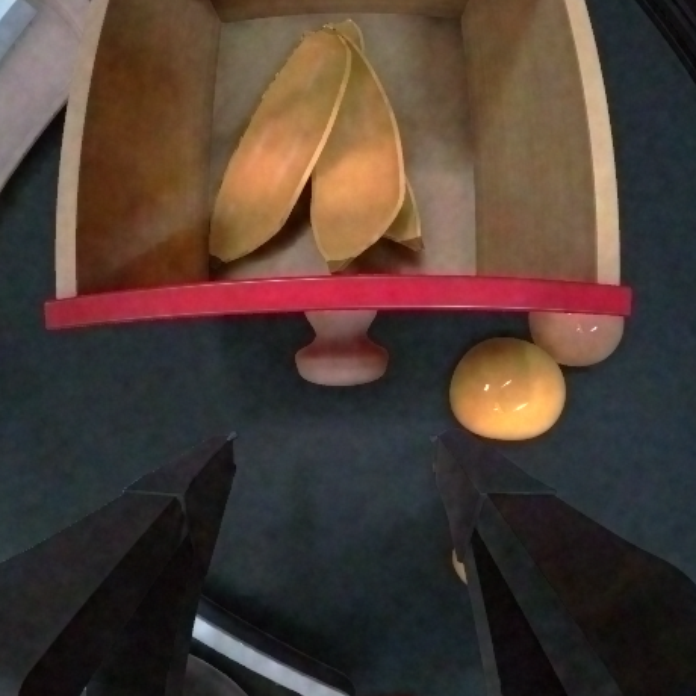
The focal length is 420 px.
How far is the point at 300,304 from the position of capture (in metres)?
0.066

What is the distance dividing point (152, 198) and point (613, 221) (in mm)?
107

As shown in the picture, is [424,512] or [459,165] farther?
[424,512]

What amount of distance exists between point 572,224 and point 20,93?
25.9cm

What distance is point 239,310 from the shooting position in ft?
0.217

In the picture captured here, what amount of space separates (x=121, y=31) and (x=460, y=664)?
30.7cm

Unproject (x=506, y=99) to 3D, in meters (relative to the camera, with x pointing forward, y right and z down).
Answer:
(0.103, 0.045, -0.074)

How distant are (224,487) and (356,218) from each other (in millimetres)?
89

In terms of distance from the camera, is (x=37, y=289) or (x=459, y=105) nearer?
(x=459, y=105)

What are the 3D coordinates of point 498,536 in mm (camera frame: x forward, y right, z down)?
(61, 25, 30)

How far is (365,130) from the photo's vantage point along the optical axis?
13.4 centimetres

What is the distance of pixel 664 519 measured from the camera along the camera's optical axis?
0.177 m

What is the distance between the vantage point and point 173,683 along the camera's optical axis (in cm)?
5.8

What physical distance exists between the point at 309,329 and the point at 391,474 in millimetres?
71

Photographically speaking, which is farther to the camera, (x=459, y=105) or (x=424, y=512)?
(x=424, y=512)

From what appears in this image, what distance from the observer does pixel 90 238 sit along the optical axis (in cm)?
7.3

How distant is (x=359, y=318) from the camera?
103mm

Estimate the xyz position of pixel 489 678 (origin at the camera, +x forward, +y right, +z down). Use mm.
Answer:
(59, 27, 62)

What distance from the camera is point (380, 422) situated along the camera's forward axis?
0.172 metres

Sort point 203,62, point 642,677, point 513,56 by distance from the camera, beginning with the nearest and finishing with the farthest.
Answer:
1. point 642,677
2. point 513,56
3. point 203,62

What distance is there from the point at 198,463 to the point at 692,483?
0.250 metres

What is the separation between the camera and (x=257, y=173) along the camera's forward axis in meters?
0.137

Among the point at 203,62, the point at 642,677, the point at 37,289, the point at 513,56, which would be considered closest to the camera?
the point at 642,677
